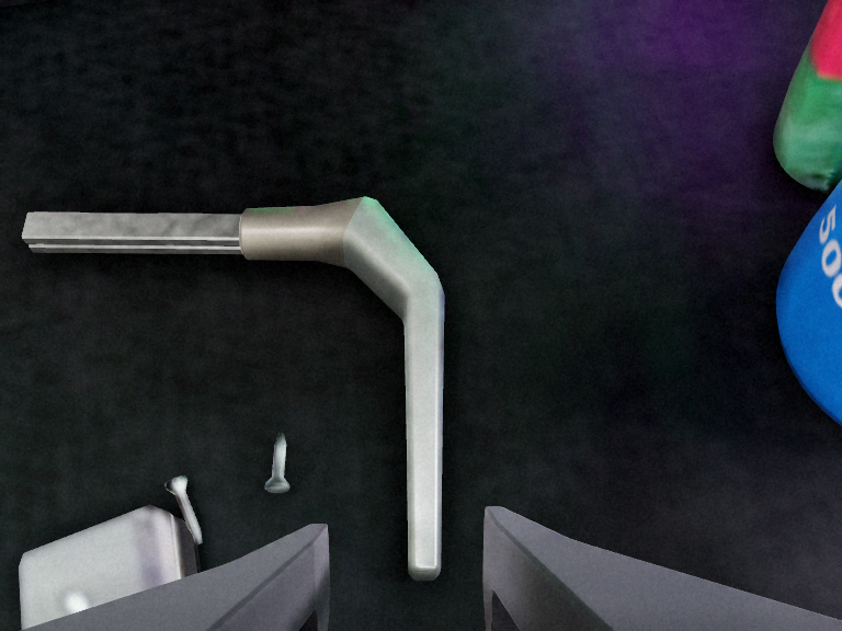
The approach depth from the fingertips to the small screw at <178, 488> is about 2 in.
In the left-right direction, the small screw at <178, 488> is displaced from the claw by 2 in left.
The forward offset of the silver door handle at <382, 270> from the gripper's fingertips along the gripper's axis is 3 in.
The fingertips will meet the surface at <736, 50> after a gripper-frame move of 4 in right, 3 in up and 6 in forward.
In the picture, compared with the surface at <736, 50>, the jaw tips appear lower.
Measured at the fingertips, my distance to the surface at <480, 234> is 4 in.
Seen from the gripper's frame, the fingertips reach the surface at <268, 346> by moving 1 in left, 0 in up and 3 in forward.
